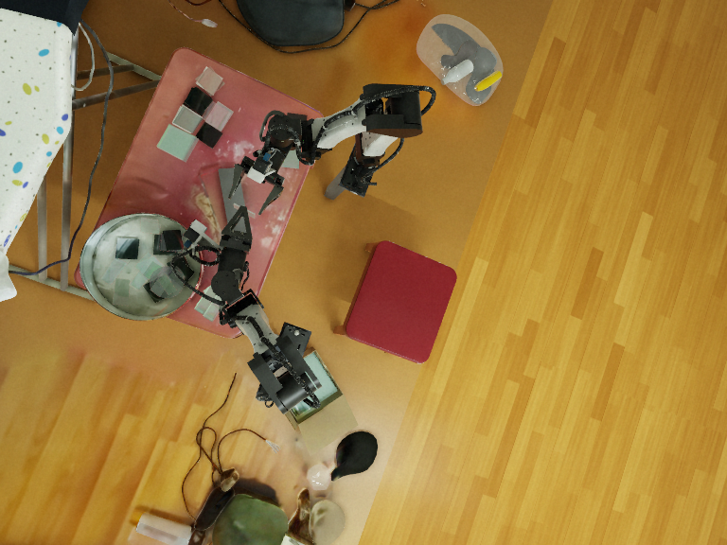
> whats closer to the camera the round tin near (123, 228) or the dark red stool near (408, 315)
The round tin.
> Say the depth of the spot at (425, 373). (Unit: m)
Around 2.00 meters.
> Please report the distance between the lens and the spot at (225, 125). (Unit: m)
Around 1.28 meters.
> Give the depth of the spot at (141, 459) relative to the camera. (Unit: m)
Around 1.73 meters.
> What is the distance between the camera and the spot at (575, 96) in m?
Around 2.20 meters.
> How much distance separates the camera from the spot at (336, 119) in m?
Around 1.01 meters.
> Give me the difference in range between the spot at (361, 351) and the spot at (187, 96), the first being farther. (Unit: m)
Around 0.69 meters.
